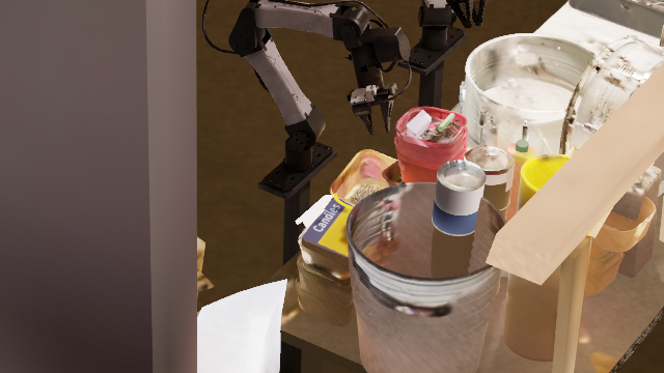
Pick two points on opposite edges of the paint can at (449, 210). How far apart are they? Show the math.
Actual span ≈ 9.1 cm
Edges: (433, 208), (478, 214)
Span in the image = √((478 − 433)² + (214 − 208)²) = 45 px
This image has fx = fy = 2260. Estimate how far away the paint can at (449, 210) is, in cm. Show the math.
Distance from the camera = focal length × actual span ÷ span in the image = 2260 × 9.1 ÷ 45 = 457.0 cm
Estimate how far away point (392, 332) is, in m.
4.455
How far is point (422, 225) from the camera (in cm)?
463.5
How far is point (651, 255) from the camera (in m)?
4.934
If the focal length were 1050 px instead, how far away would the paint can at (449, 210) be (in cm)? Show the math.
Distance from the camera = focal length × actual span ÷ span in the image = 1050 × 9.1 ÷ 45 = 212.3 cm
